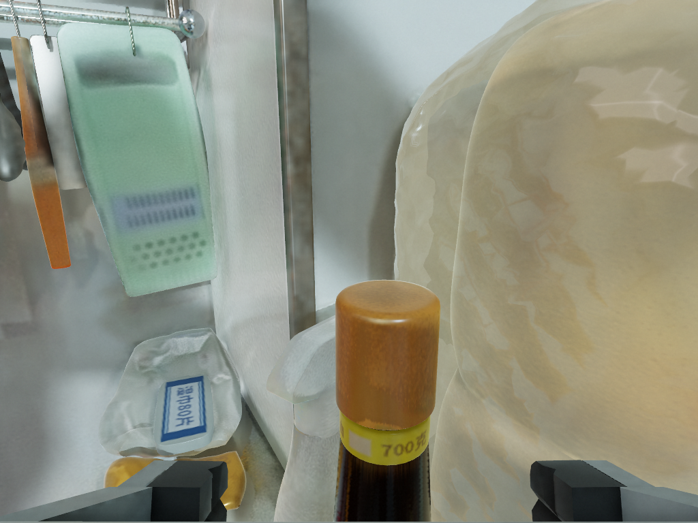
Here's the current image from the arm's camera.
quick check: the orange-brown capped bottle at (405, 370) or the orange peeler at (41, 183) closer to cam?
orange-brown capped bottle

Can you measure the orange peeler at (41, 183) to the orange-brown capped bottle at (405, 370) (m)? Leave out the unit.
0.409

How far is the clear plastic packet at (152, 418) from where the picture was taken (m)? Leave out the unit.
0.455

